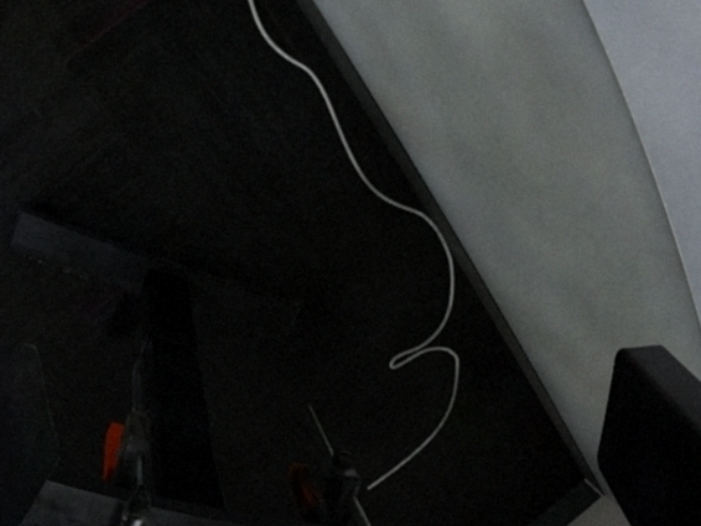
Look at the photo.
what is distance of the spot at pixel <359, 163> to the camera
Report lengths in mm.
1306
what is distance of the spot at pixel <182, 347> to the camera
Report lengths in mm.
919
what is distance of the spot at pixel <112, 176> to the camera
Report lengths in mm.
1150
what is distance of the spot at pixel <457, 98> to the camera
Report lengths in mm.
800
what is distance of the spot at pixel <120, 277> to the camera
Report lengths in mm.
1143
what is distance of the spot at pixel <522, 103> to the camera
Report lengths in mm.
648
